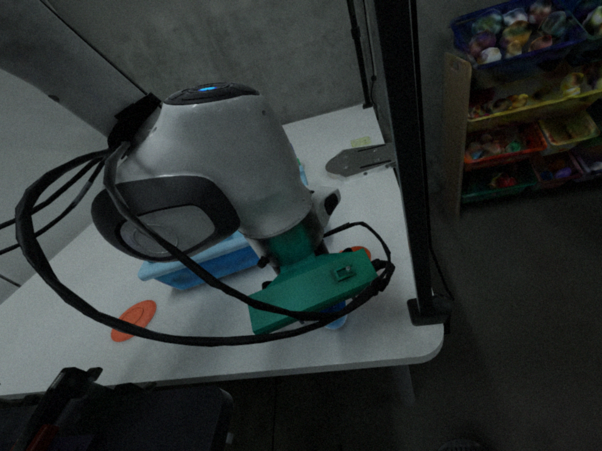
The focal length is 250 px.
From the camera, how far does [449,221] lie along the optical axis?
1.304m

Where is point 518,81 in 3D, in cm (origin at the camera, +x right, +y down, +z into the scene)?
(103.7, -68.4, 103.1)

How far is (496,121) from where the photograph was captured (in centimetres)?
93.6

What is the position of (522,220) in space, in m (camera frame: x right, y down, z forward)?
(1.158, -0.028, 1.129)

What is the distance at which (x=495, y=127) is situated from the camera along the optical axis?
3.195 feet

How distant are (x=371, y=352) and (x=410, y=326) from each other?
0.245 ft

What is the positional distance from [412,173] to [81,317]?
841mm

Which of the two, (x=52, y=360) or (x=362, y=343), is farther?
(x=52, y=360)

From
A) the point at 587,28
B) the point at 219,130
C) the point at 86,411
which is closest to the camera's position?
the point at 219,130

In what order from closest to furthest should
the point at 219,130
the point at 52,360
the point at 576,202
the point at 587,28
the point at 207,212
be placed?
1. the point at 219,130
2. the point at 207,212
3. the point at 52,360
4. the point at 587,28
5. the point at 576,202

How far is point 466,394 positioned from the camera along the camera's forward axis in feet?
2.491

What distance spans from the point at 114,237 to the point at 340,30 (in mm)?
1233

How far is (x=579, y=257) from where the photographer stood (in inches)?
35.38

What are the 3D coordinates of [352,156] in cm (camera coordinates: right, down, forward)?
(18.3, -22.7, 81.3)

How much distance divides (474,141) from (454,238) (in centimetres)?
51.3

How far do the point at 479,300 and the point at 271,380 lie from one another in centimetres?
92.7

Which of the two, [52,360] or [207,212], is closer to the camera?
[207,212]

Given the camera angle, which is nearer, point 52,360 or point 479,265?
point 52,360

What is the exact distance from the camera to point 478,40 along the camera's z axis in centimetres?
83.3

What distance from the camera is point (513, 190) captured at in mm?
1113

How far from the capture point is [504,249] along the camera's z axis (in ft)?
3.471

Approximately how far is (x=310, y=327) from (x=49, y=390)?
0.376 meters

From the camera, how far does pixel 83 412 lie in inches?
14.19
